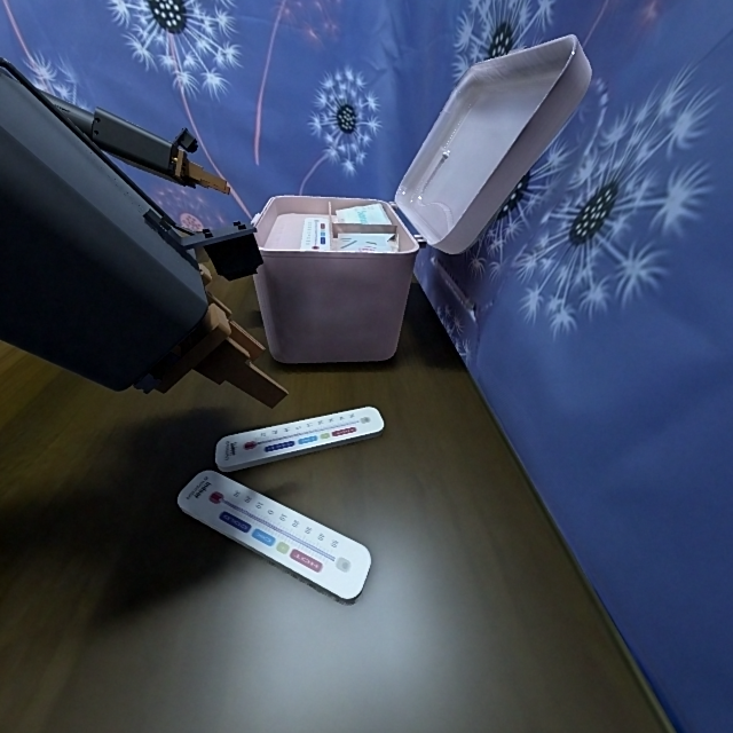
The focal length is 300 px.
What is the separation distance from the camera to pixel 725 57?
131 mm

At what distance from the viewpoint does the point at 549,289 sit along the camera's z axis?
0.231 metres

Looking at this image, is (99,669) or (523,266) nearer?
(99,669)

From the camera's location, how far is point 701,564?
0.138 metres

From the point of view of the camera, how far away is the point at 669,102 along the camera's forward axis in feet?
0.517

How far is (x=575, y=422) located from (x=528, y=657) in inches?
5.49

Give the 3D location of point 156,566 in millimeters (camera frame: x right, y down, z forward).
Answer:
(-132, 125, 185)

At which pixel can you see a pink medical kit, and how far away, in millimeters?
[498, 146], 292 millimeters

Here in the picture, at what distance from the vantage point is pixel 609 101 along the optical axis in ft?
0.693

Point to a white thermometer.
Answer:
[354,428]

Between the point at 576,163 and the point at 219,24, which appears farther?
the point at 219,24

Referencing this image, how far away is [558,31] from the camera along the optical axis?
0.252 m

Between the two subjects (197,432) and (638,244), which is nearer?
(638,244)

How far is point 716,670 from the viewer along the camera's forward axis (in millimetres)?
138

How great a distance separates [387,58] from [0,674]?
0.821 meters

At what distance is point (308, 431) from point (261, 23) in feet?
2.072

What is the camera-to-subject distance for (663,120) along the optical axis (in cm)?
15.8

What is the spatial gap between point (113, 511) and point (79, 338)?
0.619 ft

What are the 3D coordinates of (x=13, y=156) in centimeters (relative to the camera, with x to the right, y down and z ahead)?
(-8.2, -4.8, 6.8)
